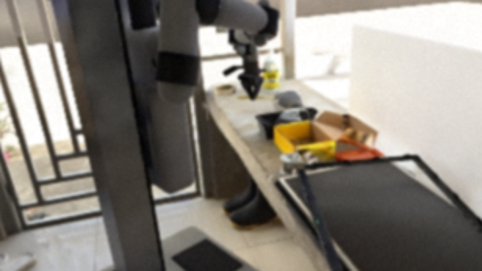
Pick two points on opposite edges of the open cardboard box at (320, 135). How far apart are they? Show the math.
Physical span ~ 29.7 cm
Edges: (273, 135), (378, 135)
Apparent span = 378 - 273 = 105 px
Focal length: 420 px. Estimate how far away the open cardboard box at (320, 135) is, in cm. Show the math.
Distance = focal length * physical span / apparent span = 420 * 29.7 / 105 = 118.8 cm
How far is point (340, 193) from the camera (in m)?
0.889
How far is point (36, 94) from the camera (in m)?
1.716
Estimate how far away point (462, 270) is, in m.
0.653
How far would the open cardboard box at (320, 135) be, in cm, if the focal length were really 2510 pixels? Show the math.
Distance = focal length * physical span / apparent span = 2510 * 29.7 / 105 = 710.0 cm
